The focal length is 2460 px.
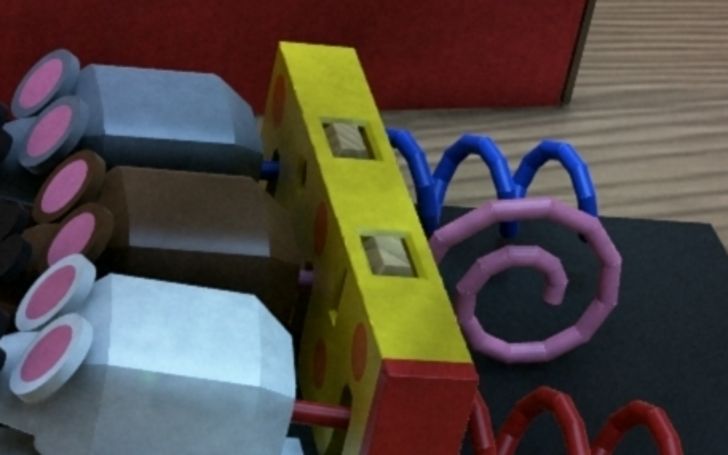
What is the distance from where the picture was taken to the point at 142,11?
2.187 ft

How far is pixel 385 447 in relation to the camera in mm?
519

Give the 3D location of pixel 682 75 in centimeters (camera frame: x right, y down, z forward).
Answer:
(10.1, -4.8, 77.8)

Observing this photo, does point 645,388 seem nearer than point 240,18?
Yes

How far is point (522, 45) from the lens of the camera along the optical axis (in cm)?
72.3

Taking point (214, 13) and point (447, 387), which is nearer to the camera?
point (447, 387)

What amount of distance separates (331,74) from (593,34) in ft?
0.635

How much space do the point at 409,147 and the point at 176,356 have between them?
0.430ft

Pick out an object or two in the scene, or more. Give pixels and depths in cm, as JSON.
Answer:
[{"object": "white mouse", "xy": [141, 355], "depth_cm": 51.1}]

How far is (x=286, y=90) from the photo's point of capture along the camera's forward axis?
61.5cm

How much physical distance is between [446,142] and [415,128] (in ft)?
0.034

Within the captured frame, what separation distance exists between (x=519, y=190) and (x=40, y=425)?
0.584 ft

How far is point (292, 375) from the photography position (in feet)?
1.726

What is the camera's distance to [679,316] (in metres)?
0.643

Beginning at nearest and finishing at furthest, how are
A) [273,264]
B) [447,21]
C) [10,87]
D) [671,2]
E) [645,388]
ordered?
[273,264] < [645,388] < [10,87] < [447,21] < [671,2]

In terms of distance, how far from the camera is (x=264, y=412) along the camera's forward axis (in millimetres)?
516

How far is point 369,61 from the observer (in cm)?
70.5

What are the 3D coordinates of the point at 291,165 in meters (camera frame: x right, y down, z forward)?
(-0.018, -0.015, 0.605)
